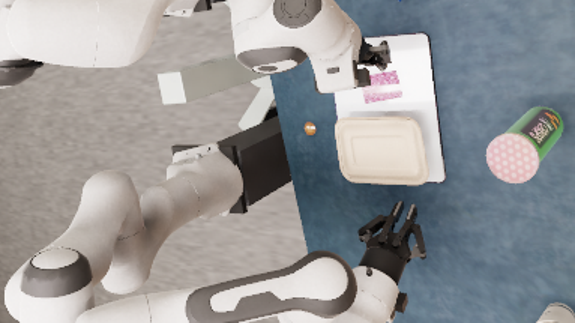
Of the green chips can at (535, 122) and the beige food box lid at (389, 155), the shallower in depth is the green chips can.
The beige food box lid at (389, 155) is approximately 0.13 m in width.
